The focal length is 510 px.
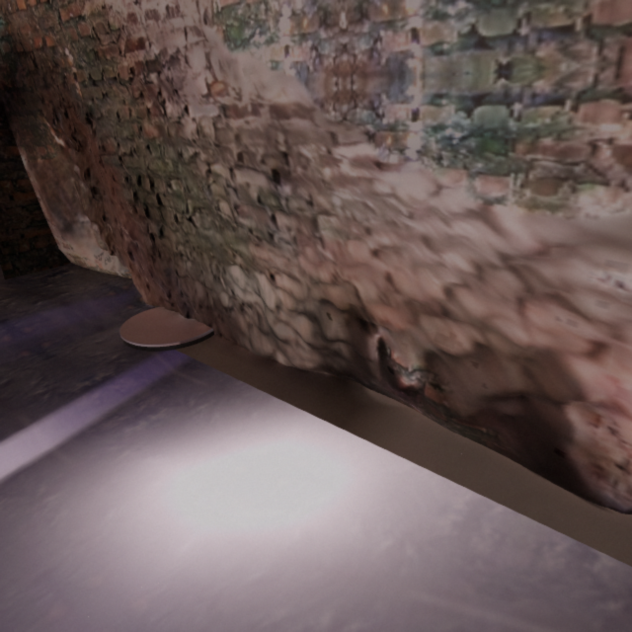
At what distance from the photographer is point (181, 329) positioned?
2115 millimetres

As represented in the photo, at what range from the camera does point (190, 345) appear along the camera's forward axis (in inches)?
80.23

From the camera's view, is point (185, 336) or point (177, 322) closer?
point (185, 336)

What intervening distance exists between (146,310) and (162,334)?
302mm

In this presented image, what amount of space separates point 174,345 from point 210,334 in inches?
6.38

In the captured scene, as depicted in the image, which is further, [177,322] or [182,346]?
[177,322]

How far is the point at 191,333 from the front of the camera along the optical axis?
6.807 ft

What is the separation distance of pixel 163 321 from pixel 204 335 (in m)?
0.248

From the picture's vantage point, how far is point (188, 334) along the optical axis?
2067 mm

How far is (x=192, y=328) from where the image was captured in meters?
2.119

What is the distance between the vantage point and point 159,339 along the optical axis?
2036 millimetres

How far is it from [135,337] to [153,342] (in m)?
0.103

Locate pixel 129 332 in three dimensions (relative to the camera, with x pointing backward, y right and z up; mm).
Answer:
(-2110, -772, -68)

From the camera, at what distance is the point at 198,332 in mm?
2080

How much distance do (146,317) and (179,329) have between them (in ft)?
0.749

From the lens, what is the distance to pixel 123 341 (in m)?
2.075

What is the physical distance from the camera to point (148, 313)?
2289 millimetres

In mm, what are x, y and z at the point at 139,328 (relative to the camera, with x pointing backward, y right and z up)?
(-2142, -743, -52)

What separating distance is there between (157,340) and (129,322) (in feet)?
0.847

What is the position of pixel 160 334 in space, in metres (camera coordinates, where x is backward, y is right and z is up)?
(-2.079, -0.636, -0.075)
